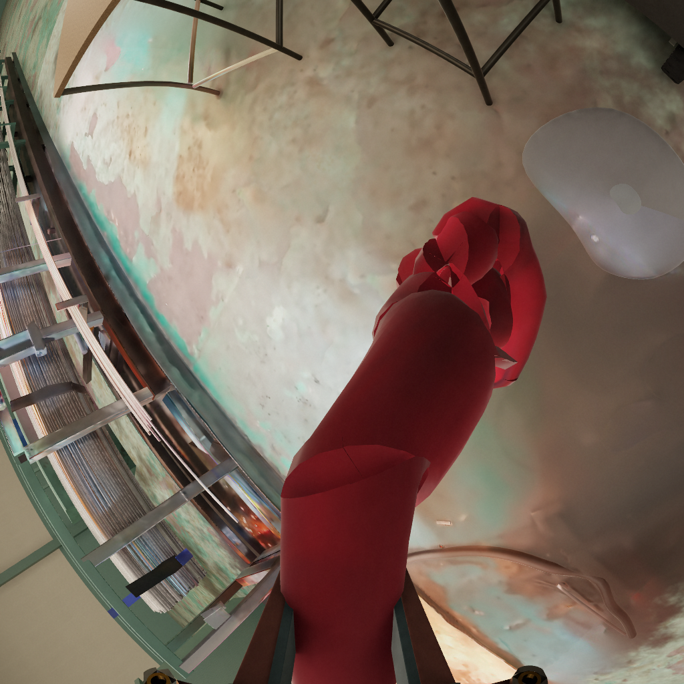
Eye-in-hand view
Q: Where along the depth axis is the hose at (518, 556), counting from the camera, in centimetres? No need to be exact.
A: 77 cm.
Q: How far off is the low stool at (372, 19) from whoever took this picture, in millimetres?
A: 473 mm.
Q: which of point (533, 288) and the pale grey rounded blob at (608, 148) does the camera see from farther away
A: The pale grey rounded blob at (608, 148).
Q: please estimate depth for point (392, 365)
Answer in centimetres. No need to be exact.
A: 13 cm.
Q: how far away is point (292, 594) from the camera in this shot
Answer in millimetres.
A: 90 mm.
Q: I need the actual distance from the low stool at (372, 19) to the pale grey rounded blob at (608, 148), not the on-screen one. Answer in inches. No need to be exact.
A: 19 in.
